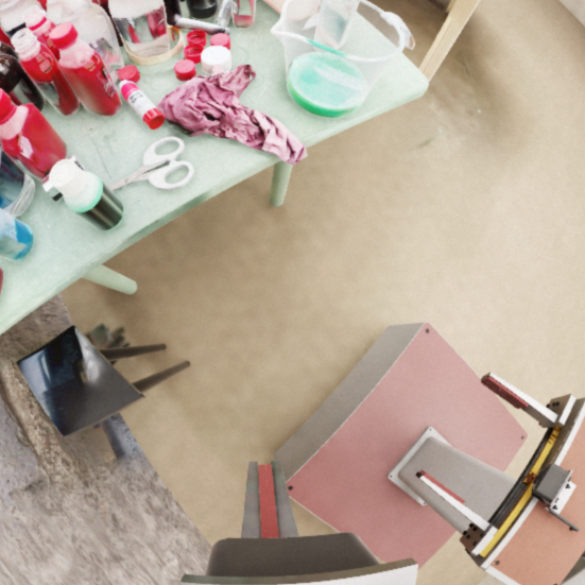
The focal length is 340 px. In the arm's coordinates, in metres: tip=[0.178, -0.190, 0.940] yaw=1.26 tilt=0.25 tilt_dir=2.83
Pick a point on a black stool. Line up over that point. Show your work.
Black stool: pixel (88, 379)
Where the gripper would land: (250, 352)
Offset right in the picture ~ -0.255 m
Offset up in the picture ~ -0.018 m
Picture right, in the arm's axes = (cos(yaw), sin(yaw)) = (cos(1.26), sin(1.26)) = (0.306, 0.952)
Picture up, in the arm's axes = (-sin(yaw), cos(yaw)) = (-0.952, 0.306)
Move = offset right * picture right + offset up * picture up = -0.255 * (0.306, 0.952) + (-0.018) * (-0.952, 0.306) = (-0.061, -0.248) m
Goal = tip + move = (0.178, -0.190) + (-0.061, -0.248) = (0.117, -0.438) m
Length of the move = sqrt((-0.061)**2 + (-0.248)**2) = 0.255 m
Already lined up (within 0.02 m)? 0.255 >= 0.02, so no
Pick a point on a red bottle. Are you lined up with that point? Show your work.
Red bottle: pixel (37, 140)
Where the gripper would land: (250, 352)
Offset right in the picture ~ -0.258 m
Offset up in the picture ~ 0.278 m
Picture right, in the arm's axes = (cos(yaw), sin(yaw)) = (cos(1.26), sin(1.26)) = (0.306, 0.952)
Picture up, in the arm's axes = (-sin(yaw), cos(yaw)) = (-0.952, 0.306)
Move = offset right * picture right + offset up * picture up = -0.258 * (0.306, 0.952) + 0.278 * (-0.952, 0.306) = (-0.344, -0.161) m
Goal = tip + move = (0.178, -0.190) + (-0.344, -0.161) = (-0.166, -0.351) m
Length of the move = sqrt((-0.344)**2 + (-0.161)**2) = 0.380 m
Lined up (within 0.02 m)? 0.380 >= 0.02, so no
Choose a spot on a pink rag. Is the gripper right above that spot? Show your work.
Pink rag: pixel (184, 104)
Where the gripper would land: (250, 352)
Offset right in the picture ~ -0.086 m
Offset up in the picture ~ 0.334 m
Picture right, in the arm's axes = (cos(yaw), sin(yaw)) = (cos(1.26), sin(1.26)) = (0.306, 0.952)
Picture up, in the arm's axes = (-sin(yaw), cos(yaw)) = (-0.952, 0.306)
Move = offset right * picture right + offset up * picture up = -0.086 * (0.306, 0.952) + 0.334 * (-0.952, 0.306) = (-0.344, 0.020) m
Goal = tip + move = (0.178, -0.190) + (-0.344, 0.020) = (-0.166, -0.170) m
Length of the move = sqrt((-0.344)**2 + 0.020**2) = 0.345 m
Lined up (within 0.02 m)? 0.345 >= 0.02, so no
